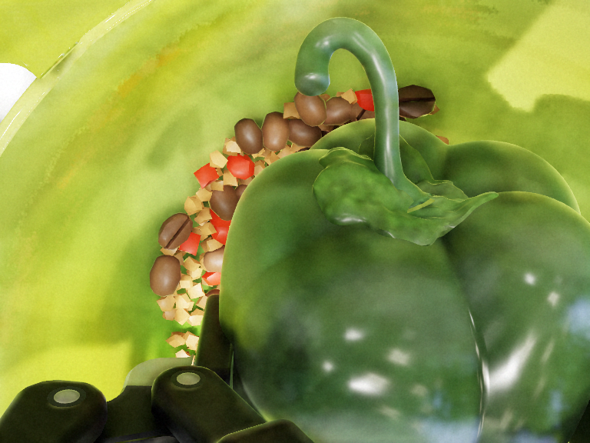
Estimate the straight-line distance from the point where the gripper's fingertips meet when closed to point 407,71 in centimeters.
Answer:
6.5

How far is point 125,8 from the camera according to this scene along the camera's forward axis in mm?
110

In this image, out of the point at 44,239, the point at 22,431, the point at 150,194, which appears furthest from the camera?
the point at 150,194

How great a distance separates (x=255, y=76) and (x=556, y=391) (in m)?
0.103

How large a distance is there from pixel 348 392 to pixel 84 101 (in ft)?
0.260

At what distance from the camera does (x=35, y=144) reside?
0.138 metres

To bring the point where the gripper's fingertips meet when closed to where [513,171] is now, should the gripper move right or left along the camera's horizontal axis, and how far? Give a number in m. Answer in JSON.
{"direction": "right", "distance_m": 0.024}

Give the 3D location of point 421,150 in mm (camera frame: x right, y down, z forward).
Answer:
(27, -15, 152)

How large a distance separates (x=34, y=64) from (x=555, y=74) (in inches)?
4.75

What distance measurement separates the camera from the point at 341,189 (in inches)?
5.19

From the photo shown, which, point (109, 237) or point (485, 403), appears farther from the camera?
point (109, 237)

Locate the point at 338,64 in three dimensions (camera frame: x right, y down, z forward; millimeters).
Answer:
(11, -40, 182)

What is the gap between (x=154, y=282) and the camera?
0.196 m

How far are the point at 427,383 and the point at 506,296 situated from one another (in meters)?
0.020

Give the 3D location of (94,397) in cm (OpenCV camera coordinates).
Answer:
(-3.1, 2.7, 11.0)

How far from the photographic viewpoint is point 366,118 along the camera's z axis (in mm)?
188

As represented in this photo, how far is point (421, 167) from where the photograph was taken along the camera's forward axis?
148 millimetres

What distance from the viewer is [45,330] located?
0.176 metres

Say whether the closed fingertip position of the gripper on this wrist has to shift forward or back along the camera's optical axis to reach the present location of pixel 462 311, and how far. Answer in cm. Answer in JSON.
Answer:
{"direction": "back", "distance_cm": 5.2}

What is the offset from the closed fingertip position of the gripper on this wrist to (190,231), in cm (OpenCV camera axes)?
(-5.1, -2.2, 2.3)

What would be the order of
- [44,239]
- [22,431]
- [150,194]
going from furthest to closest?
1. [150,194]
2. [44,239]
3. [22,431]

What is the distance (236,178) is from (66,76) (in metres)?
0.080

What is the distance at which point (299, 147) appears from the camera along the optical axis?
0.649ft

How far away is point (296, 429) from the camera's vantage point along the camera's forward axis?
0.323ft

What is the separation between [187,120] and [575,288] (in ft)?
0.340

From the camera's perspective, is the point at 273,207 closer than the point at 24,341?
Yes
